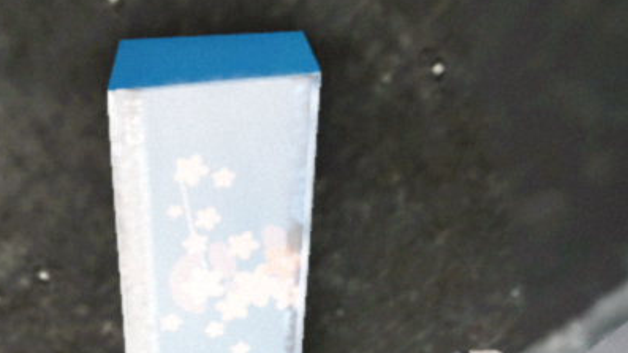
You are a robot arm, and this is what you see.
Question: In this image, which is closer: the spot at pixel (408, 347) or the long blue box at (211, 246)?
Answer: the long blue box at (211, 246)

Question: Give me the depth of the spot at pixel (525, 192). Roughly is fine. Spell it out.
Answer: twenty-six centimetres

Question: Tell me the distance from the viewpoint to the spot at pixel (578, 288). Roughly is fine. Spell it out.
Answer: twenty-eight centimetres

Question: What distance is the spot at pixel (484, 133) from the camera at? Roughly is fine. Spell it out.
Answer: twenty-five centimetres

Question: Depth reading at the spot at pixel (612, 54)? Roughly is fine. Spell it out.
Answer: twenty-four centimetres

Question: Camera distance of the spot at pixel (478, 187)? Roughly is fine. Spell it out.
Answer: twenty-five centimetres

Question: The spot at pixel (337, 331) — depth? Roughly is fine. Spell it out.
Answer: twenty-seven centimetres

